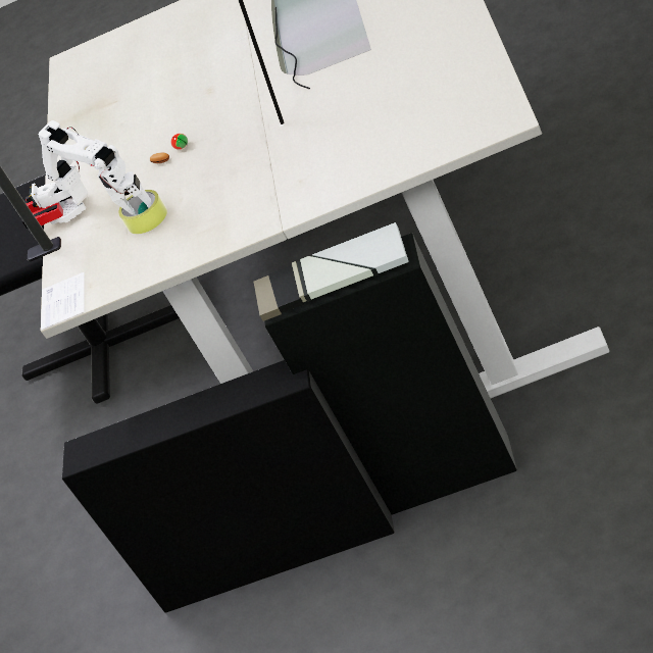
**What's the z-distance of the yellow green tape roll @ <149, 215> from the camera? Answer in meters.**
3.35 m

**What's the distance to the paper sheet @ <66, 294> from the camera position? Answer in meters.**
3.32 m

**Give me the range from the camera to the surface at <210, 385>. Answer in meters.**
4.12 m

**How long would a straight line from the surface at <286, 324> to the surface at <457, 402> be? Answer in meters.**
0.44 m

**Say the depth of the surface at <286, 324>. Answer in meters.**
3.13 m

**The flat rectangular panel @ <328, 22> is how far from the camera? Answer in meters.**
3.73 m

